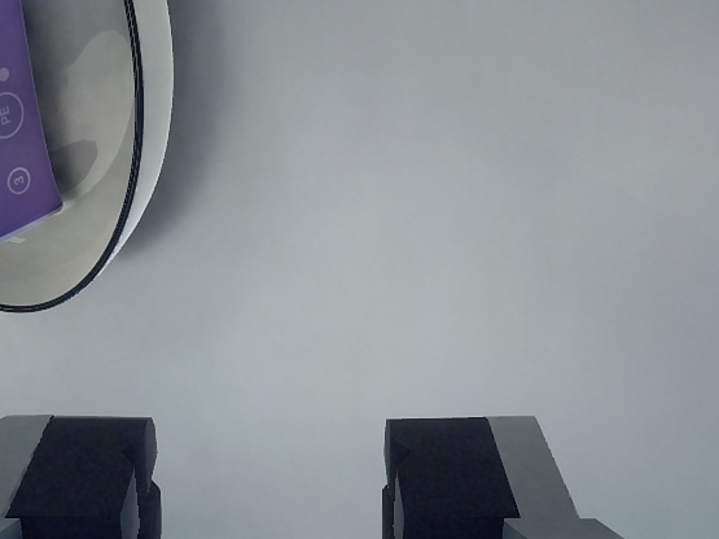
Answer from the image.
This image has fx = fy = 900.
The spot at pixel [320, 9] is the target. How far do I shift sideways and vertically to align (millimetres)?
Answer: 7 mm right, then 25 mm up
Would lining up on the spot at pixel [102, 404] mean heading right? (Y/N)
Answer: N
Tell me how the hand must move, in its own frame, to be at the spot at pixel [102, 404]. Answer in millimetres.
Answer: 71 mm left, then 127 mm down, then 205 mm forward
